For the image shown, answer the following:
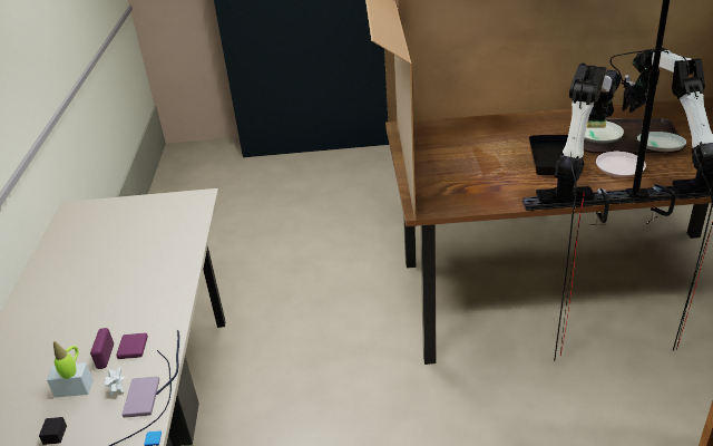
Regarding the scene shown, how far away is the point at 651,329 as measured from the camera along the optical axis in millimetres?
3009

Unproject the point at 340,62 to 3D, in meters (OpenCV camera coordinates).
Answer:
(-0.099, -0.977, 4.246)

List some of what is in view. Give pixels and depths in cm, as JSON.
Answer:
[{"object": "dirty plate", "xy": [656, 143], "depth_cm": 282.7}]

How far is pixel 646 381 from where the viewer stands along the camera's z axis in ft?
9.087

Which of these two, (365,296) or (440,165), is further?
(365,296)

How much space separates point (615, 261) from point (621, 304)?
0.326 metres

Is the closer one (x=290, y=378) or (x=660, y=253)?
(x=290, y=378)

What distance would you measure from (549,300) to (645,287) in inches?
18.11

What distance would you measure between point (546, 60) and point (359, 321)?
1429 mm

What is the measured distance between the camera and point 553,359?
2.904 m

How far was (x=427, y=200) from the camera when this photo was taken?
262.0cm

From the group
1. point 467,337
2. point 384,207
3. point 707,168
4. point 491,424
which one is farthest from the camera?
point 384,207

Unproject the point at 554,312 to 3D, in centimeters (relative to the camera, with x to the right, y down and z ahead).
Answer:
(89.4, 40.5, 313.8)

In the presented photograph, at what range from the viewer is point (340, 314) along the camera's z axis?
3.227m

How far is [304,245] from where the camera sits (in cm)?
370.2

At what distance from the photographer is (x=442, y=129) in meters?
3.087

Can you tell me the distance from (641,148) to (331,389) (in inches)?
59.30

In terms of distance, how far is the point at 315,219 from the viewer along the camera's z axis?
3.907 m
